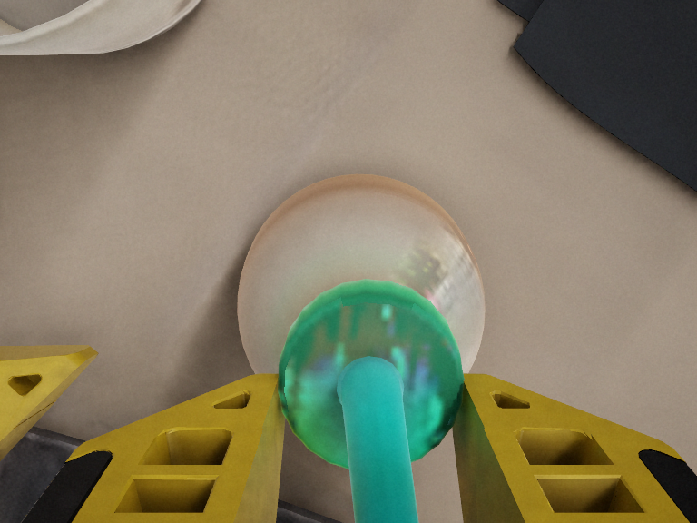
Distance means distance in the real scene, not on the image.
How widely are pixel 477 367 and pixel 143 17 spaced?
0.139 meters

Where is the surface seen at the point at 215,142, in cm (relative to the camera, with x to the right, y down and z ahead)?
(-4.0, -3.6, 23.0)

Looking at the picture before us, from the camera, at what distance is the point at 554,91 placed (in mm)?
228

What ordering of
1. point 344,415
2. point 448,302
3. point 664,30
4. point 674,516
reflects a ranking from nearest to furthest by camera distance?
point 674,516 → point 344,415 → point 448,302 → point 664,30

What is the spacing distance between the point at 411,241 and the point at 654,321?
108 millimetres

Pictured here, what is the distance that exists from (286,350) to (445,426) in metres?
0.029

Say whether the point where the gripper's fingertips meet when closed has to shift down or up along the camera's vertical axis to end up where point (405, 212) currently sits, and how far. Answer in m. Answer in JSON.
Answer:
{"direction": "up", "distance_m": 0.035}

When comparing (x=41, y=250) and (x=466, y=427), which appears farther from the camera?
(x=41, y=250)

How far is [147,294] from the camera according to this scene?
0.236m

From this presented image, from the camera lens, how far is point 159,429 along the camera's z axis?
4.41 inches

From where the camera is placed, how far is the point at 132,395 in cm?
24.0

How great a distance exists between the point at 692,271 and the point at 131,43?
0.178 m

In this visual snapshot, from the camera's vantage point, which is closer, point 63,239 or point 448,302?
point 448,302

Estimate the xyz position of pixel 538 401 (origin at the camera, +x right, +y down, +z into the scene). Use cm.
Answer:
(3.0, 2.2, 12.0)

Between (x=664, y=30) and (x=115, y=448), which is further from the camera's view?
(x=664, y=30)

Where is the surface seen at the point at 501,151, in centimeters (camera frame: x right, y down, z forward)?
(4.6, -3.3, 23.0)

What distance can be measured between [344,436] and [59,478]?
0.153 feet

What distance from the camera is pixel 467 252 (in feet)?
0.618

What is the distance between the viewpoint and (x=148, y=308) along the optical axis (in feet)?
0.777

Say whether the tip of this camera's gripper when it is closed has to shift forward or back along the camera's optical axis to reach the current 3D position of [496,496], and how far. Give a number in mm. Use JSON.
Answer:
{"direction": "back", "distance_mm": 32}

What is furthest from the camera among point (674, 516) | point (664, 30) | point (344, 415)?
point (664, 30)

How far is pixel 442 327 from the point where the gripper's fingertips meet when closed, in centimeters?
2.1

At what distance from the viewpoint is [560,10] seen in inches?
8.68

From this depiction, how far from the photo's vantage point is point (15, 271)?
0.771 feet

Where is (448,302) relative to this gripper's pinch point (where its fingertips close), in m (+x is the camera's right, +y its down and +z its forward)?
(0.018, -0.015, 0.028)

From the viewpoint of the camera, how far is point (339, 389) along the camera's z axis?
12.5 centimetres
